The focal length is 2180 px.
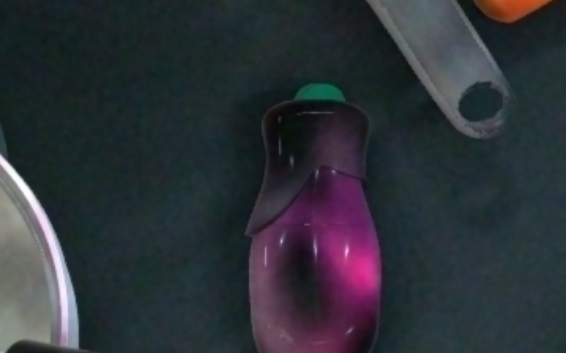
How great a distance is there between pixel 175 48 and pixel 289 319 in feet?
0.288

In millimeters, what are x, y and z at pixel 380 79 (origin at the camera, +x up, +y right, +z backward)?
(26, 26, -581)

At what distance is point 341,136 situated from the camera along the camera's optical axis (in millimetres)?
553

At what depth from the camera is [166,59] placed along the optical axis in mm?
583

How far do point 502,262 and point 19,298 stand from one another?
126mm

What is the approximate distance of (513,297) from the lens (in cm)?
57.0

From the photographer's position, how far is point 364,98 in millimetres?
580

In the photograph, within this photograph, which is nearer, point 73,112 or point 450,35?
point 450,35

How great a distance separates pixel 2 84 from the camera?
58.4 centimetres

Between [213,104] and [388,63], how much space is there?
0.157 feet

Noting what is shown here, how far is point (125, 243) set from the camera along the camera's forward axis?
57.6 cm

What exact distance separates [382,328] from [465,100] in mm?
65

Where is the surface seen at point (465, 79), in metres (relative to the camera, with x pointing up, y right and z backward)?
(0.024, 0.045, -0.541)

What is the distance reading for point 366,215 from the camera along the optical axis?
0.550 meters

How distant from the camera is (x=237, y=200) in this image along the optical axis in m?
0.577
